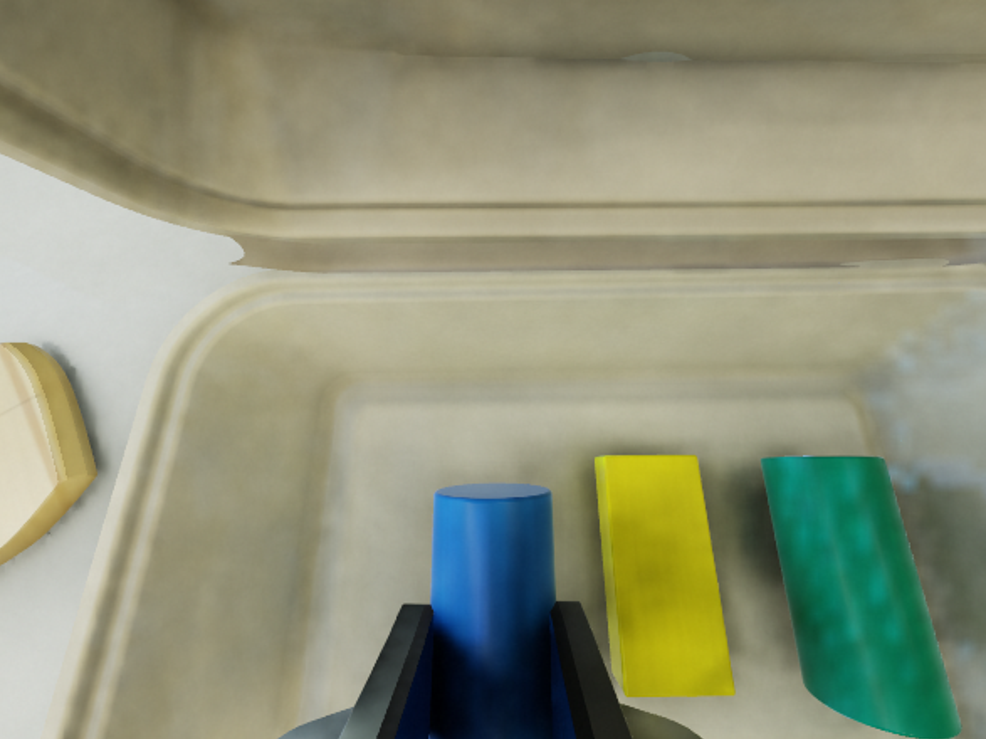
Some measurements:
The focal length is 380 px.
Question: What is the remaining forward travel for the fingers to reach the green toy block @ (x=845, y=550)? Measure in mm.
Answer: 8 mm

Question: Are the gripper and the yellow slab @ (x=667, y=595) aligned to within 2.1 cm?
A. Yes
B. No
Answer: B

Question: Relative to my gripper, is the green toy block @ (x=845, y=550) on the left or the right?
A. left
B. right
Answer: B

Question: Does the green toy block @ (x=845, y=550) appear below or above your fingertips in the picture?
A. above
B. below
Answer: A

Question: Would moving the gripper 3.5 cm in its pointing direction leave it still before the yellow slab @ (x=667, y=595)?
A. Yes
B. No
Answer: B

